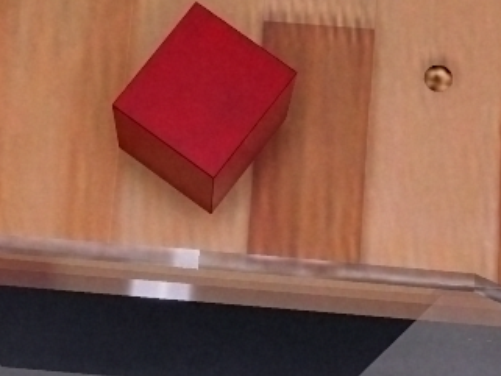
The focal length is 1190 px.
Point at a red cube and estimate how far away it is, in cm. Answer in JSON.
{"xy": [227, 89], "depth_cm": 26.3}
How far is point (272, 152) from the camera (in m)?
0.291
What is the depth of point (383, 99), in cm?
29.3
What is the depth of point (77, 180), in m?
0.290
